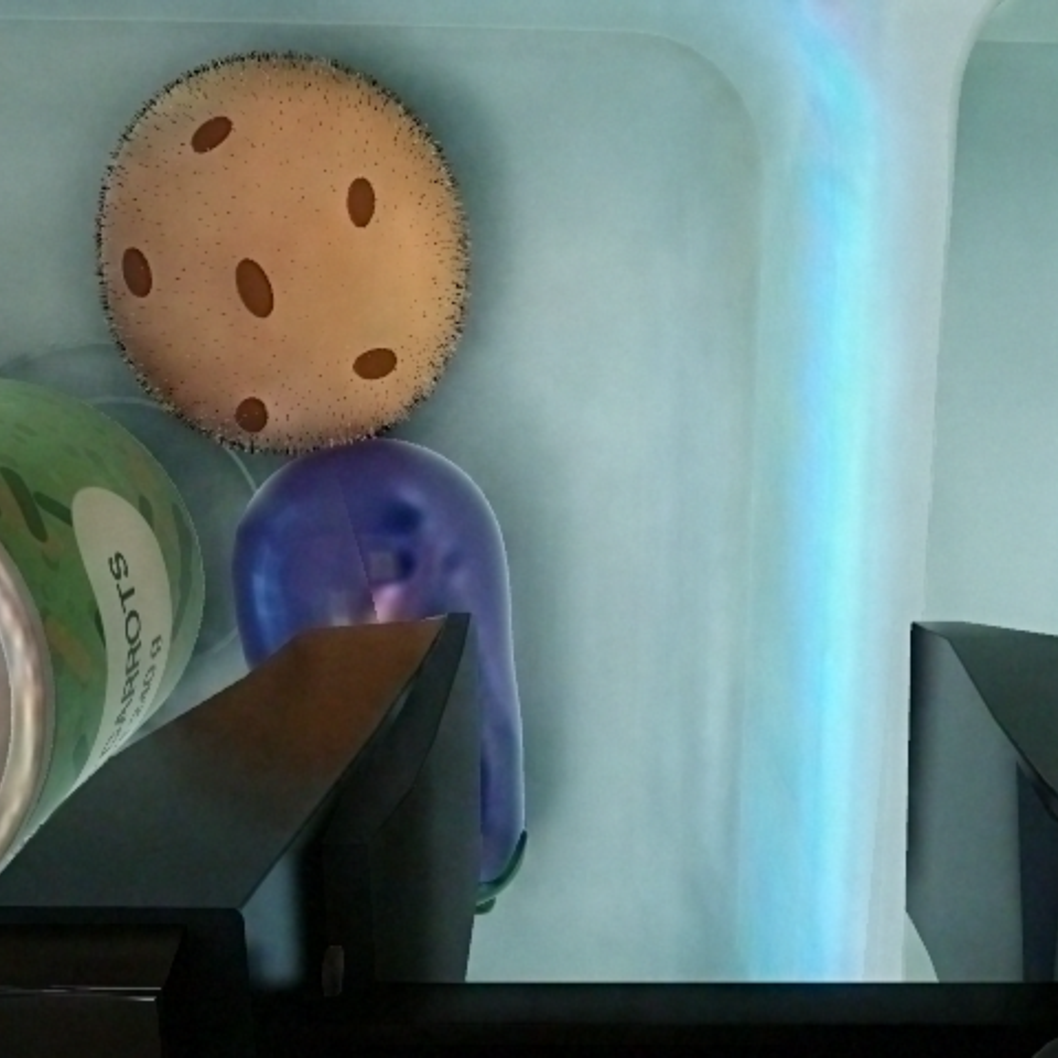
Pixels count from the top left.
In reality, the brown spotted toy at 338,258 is 5.0 centimeters wide.
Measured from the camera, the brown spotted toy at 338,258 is 16.4 centimeters away.
